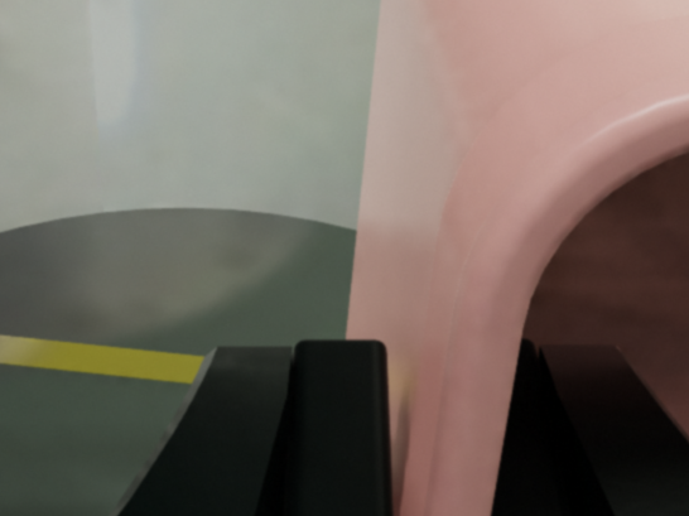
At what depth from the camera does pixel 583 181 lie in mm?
72

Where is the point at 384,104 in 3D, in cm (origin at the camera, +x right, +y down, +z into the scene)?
(0.4, -1.6, 15.3)

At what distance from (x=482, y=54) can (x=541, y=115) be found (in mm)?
22

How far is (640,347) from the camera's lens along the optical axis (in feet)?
0.633

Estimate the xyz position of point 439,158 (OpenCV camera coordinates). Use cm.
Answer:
(0.7, -0.7, 10.3)

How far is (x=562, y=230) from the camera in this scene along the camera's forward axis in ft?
0.241

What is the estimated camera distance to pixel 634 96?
7.3cm

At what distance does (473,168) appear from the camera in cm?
8.2

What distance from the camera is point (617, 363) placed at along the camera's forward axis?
0.108 meters

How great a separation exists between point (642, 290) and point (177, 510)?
4.44 inches

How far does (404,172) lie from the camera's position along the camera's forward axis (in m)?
0.127

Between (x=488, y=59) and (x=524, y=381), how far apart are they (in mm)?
26

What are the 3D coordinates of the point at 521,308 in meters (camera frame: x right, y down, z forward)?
(0.009, 0.003, 0.076)

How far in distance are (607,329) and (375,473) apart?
3.87 inches

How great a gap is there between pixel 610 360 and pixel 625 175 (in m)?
0.039

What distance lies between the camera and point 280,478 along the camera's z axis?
10.1 centimetres

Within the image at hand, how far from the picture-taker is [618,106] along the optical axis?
2.85 inches
